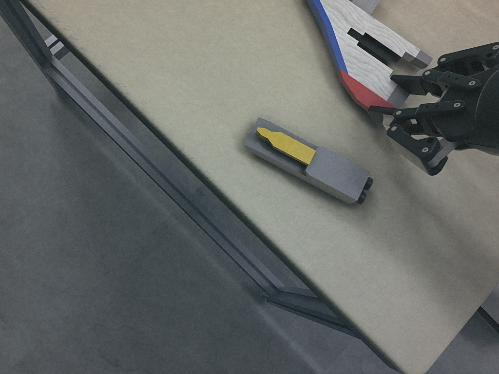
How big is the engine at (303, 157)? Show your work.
Real size ≈ 12.3 cm
Opposite edges: (251, 130), (362, 189)
Apparent size = √((362 − 251)² + (189 − 130)²) = 126 px
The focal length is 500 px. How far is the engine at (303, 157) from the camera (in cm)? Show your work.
Distance from the camera = focal length × real size ÷ apparent size = 500 × 12.3 ÷ 126 = 48.8 cm
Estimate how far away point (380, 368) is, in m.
1.378
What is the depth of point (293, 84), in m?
0.525
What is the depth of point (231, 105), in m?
0.513
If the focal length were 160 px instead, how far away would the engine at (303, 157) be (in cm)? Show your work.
Distance from the camera = focal length × real size ÷ apparent size = 160 × 12.3 ÷ 126 = 15.6 cm
